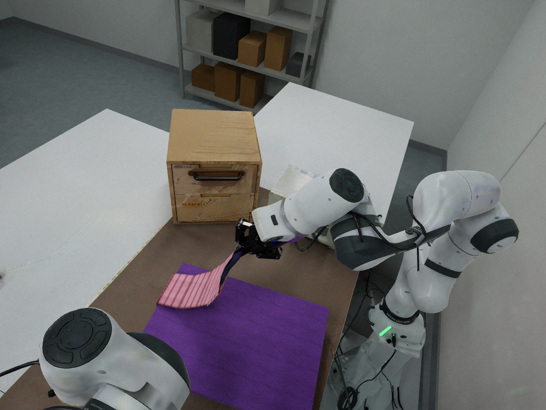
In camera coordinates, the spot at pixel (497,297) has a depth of 1.52 m.
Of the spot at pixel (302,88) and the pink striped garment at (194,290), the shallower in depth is the pink striped garment at (194,290).
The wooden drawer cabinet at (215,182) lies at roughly 1.29 m from the camera.
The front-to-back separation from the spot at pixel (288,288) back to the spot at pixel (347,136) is 0.78 m.
